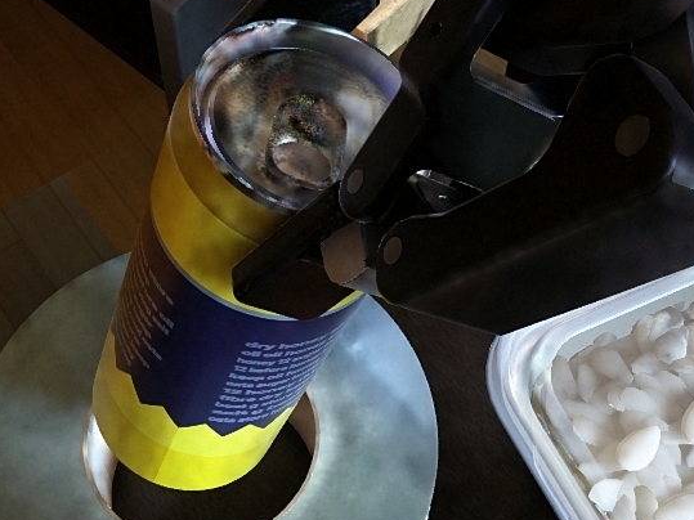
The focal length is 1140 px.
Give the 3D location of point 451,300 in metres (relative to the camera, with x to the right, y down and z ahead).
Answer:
(0.017, 0.006, 0.183)

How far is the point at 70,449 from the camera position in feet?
1.197

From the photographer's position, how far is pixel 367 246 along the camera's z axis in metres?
0.205

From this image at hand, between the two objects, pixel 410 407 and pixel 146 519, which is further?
pixel 146 519

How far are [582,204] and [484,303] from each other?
3.2cm

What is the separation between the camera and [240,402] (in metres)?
0.284

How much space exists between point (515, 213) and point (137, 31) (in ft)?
4.045

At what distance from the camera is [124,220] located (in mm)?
1351

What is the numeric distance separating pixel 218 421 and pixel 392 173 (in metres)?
0.121

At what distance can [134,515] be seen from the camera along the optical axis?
0.404 meters

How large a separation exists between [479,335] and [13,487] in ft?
0.610

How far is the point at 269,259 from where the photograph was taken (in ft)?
0.723

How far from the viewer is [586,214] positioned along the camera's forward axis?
156mm

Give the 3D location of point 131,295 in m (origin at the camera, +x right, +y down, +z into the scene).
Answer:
(-0.053, 0.009, 0.278)

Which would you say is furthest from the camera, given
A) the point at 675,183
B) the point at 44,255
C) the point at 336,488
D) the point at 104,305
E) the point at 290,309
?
the point at 44,255

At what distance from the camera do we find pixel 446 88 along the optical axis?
187mm

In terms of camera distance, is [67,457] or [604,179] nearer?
[604,179]

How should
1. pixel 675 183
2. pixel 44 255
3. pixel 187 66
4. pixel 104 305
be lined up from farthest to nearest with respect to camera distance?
1. pixel 44 255
2. pixel 187 66
3. pixel 104 305
4. pixel 675 183

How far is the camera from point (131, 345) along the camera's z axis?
0.941ft

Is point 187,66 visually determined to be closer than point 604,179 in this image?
No

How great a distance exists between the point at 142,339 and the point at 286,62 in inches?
3.14

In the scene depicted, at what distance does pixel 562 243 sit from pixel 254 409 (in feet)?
0.472

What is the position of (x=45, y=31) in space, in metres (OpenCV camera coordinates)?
(-0.403, -0.306, 1.507)
